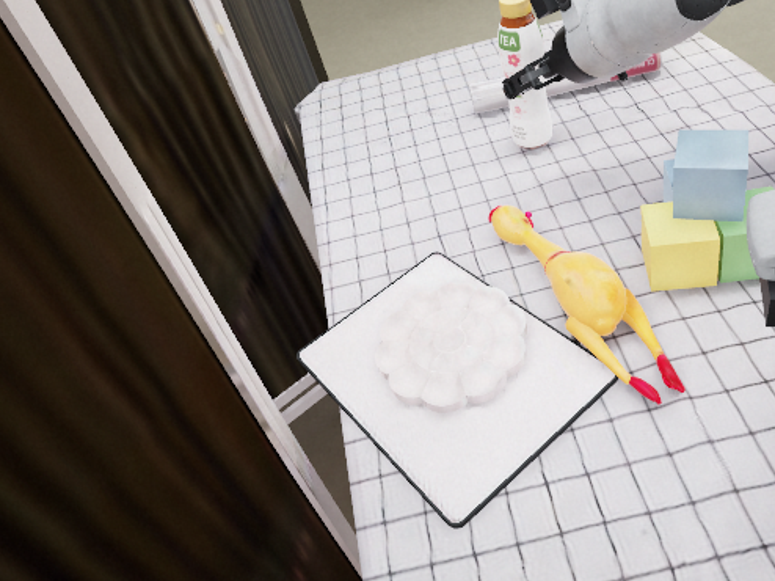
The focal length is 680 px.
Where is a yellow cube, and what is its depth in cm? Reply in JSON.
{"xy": [672, 242], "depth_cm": 73.2}
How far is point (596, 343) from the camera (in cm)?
71.4
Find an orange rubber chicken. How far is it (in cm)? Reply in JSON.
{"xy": [595, 303], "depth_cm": 71.4}
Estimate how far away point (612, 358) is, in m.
0.701
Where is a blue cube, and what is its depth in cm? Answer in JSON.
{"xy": [705, 193], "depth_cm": 72.3}
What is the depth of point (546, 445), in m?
0.662
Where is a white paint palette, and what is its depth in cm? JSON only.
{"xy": [485, 333], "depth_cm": 77.5}
